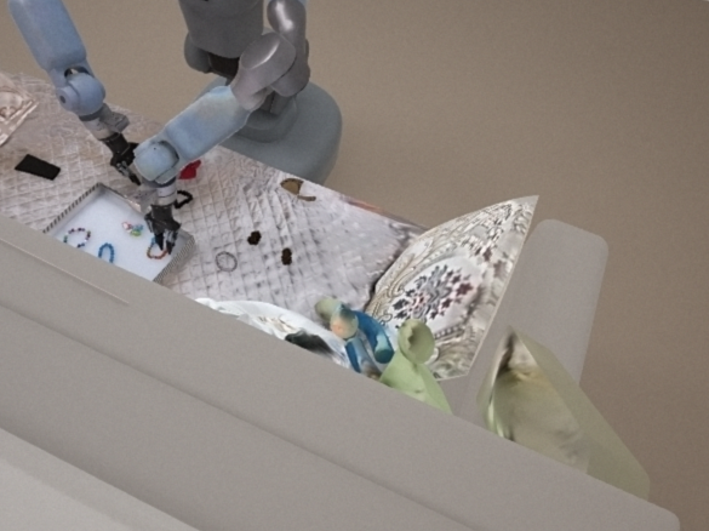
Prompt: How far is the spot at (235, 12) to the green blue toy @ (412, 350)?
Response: about 100.2 centimetres

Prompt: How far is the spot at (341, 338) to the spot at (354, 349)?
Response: about 7.2 centimetres

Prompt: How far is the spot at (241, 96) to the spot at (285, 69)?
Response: about 11.0 centimetres

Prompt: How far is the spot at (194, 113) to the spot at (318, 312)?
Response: about 54.4 centimetres

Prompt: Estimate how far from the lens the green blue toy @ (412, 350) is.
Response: about 86.7 centimetres

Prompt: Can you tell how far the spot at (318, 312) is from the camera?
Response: about 133.3 centimetres

